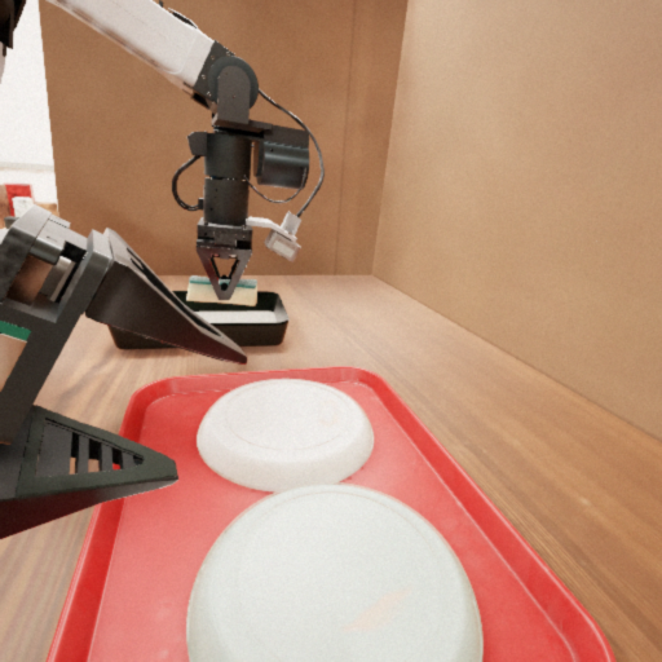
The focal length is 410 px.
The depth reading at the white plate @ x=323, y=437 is 39.2 cm.
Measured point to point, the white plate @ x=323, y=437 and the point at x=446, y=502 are 12.2 cm apart.
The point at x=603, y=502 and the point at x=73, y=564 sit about 43.1 cm from each other.
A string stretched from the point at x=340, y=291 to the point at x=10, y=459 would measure 88.0 cm.
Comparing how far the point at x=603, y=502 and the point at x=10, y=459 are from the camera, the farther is the point at x=603, y=502.
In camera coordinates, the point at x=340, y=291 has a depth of 101.0 cm.
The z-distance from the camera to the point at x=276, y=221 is 107.6 cm.
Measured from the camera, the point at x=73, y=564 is 27.7 cm away.
